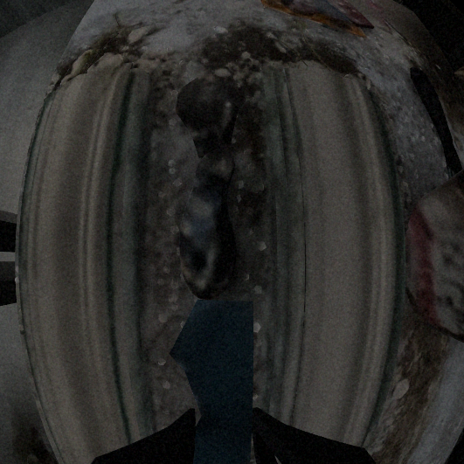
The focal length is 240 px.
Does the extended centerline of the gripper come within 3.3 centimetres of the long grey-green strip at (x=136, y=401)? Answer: no
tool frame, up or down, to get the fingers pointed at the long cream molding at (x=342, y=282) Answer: The gripper should go up.
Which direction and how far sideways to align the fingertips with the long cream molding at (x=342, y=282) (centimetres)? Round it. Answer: 8 centimetres right, approximately.
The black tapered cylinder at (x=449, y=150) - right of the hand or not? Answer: yes
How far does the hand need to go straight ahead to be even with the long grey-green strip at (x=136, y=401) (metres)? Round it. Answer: It's 0.04 metres.
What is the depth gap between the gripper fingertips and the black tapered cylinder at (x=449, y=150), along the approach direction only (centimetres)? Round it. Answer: 4 centimetres along the approach axis.
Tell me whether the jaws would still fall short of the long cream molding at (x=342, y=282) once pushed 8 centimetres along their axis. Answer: no
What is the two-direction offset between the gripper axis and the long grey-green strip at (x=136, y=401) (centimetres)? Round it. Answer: It's 6 centimetres left and 2 centimetres down in the gripper's frame.
